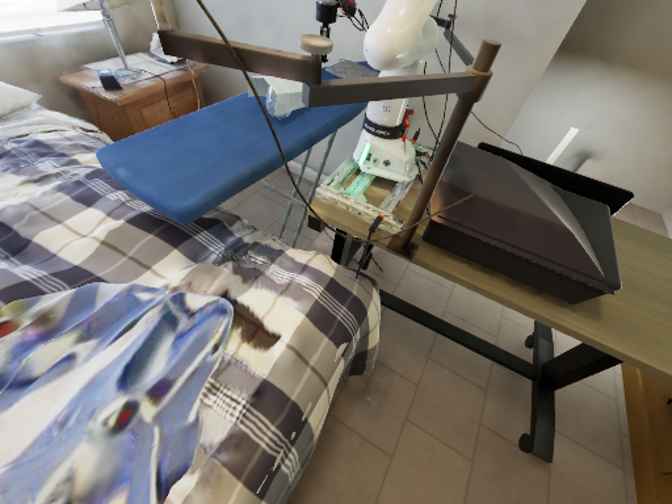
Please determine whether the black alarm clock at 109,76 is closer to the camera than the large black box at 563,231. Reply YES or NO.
NO
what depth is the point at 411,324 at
approx. 156.5 cm
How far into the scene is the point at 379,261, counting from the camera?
approx. 182.6 cm
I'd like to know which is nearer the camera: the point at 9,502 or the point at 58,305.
the point at 9,502
